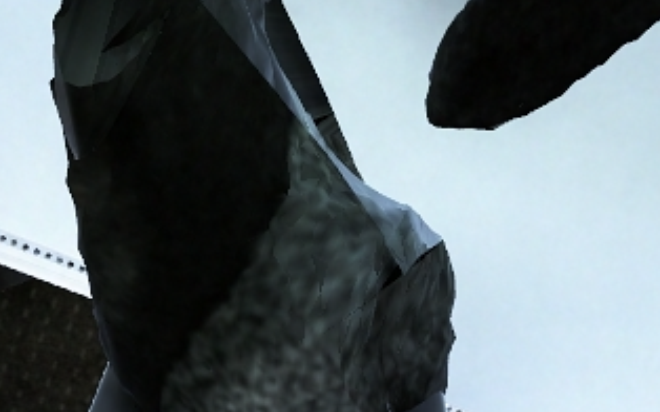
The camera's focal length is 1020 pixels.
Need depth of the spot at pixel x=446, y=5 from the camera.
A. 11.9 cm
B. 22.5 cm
B. 22.5 cm
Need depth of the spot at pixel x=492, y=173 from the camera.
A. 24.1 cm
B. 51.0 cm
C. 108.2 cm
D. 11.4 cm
A. 24.1 cm
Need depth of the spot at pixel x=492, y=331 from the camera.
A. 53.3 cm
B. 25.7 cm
B. 25.7 cm
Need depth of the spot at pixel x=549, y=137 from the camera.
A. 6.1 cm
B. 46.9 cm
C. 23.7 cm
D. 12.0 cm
C. 23.7 cm
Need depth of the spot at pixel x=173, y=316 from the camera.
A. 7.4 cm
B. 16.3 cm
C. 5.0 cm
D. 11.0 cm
D. 11.0 cm
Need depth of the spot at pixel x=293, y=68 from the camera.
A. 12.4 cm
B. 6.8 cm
A. 12.4 cm
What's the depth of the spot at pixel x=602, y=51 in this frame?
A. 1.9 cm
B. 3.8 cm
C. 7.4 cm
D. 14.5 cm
D. 14.5 cm
